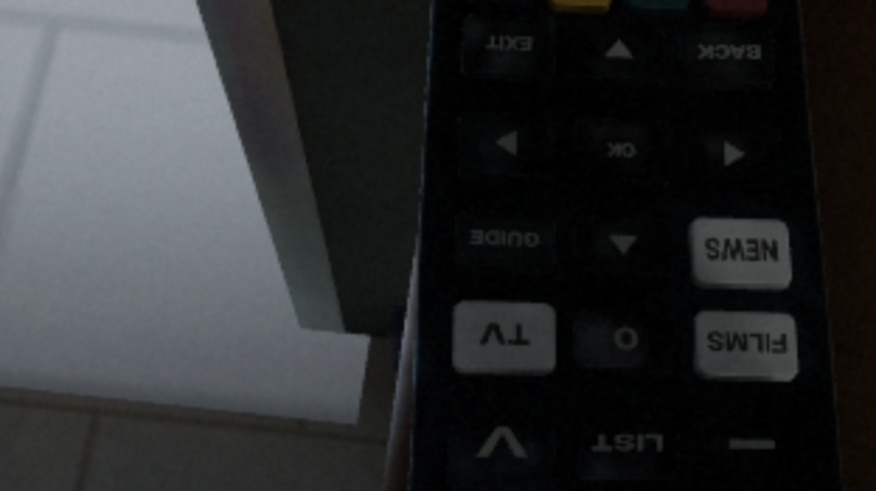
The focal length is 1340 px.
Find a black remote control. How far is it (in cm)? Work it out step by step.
Position in the image: (565, 304)
Endpoints: (415, 311), (828, 311)
Size in the image = 828 - 415 = 413 px
Actual size ≈ 4.2 cm
Distance = focal length × actual size / size in the image = 1340 × 4.2 / 413 = 13.6 cm
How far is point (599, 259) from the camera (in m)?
0.137
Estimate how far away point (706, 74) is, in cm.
14.7
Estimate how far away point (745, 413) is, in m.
0.133
